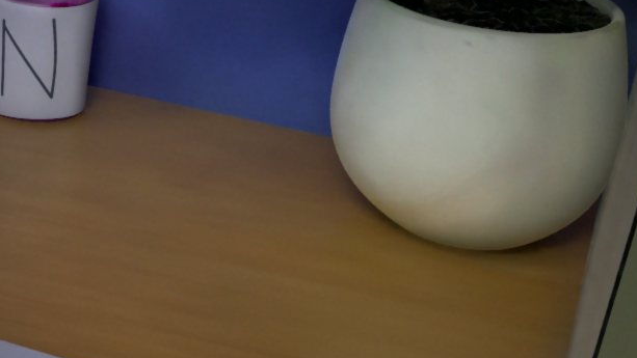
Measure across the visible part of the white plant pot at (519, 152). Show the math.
Physical span ~ 18.9 cm
Edge pixels: (330, 109), (626, 109)
Span in pixels = 626 - 330 = 296 px
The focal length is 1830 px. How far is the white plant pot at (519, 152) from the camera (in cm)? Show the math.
Distance from the camera = focal length * physical span / span in pixels = 1830 * 18.9 / 296 = 116.8 cm
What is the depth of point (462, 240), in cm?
118.1
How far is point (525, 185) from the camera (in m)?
1.14
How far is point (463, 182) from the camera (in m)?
1.14
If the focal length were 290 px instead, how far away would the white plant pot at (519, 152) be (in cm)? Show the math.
Distance from the camera = focal length * physical span / span in pixels = 290 * 18.9 / 296 = 18.5 cm
